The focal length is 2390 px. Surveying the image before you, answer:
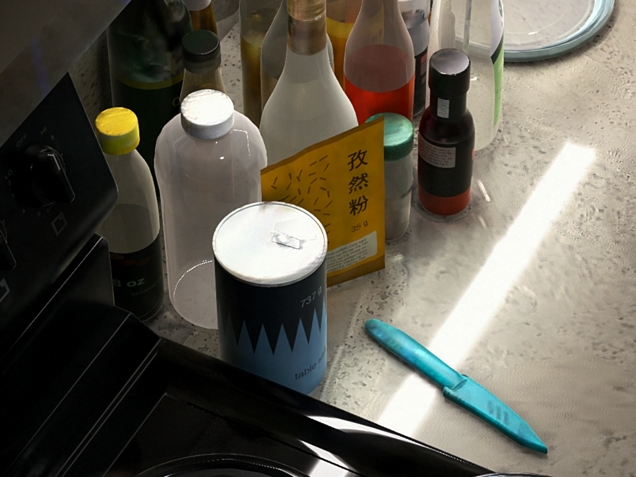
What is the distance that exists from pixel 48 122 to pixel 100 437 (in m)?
0.255

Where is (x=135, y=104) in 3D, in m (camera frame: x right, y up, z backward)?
(-0.148, 0.109, -1.944)

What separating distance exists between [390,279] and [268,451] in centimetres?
23.9

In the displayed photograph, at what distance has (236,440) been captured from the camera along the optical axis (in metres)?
1.785

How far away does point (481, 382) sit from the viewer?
1.880 metres

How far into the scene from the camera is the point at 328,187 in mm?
1865

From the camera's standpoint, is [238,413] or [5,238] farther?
[238,413]

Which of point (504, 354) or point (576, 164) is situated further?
point (576, 164)

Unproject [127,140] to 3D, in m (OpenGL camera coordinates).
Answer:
(-0.143, 0.074, -1.794)

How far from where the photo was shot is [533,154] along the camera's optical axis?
2057mm

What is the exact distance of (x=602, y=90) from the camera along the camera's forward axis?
2.111m

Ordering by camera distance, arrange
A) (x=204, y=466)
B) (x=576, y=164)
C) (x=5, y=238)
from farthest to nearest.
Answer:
(x=576, y=164) > (x=204, y=466) > (x=5, y=238)

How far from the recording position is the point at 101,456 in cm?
176.9

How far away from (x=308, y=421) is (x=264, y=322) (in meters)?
0.081

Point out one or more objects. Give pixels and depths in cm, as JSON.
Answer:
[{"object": "dark sauce bottle", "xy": [440, 181], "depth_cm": 197.0}]

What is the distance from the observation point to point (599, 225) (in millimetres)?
1997

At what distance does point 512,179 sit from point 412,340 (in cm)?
21.2

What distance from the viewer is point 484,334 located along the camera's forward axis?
6.282 ft
